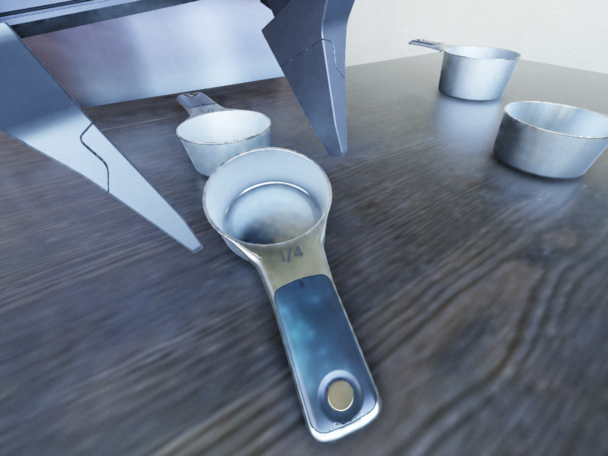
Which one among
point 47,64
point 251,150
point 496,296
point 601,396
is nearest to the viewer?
point 601,396

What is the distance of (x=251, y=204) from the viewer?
16.1 cm

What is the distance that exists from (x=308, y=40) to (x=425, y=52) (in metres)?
1.590

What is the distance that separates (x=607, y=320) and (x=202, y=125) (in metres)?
0.268

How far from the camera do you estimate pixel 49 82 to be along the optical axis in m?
0.073

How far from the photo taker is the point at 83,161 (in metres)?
0.085

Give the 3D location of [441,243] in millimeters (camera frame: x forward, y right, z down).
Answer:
(147, 77, 9)

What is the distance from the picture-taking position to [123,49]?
15.13 inches

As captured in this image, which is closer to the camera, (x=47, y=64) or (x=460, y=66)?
(x=460, y=66)

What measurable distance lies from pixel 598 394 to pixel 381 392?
0.248 feet

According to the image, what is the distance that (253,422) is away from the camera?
93 millimetres

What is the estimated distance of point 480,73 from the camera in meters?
0.299

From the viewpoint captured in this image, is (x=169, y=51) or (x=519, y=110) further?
(x=169, y=51)

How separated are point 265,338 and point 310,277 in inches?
1.21

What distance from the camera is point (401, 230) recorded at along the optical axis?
0.157m

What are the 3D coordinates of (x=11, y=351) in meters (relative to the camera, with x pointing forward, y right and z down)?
(0.119, -0.111, 0.047)

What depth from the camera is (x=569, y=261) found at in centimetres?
13.1
